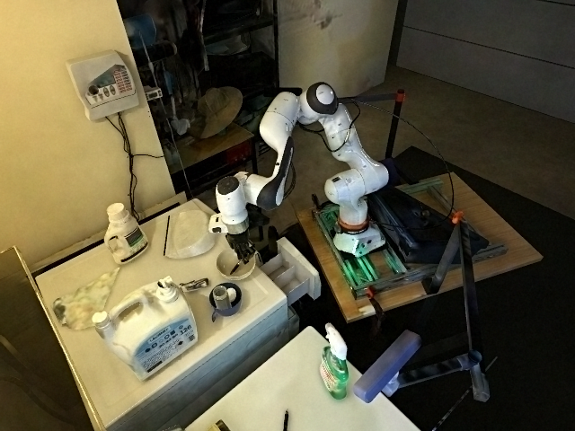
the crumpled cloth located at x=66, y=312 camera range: 1.19 m.
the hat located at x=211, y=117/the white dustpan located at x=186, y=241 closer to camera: The white dustpan.
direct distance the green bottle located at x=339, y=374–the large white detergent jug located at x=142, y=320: 0.55 m.
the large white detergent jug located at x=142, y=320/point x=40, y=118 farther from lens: Point x=40, y=118.
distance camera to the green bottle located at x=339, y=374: 0.98 m.
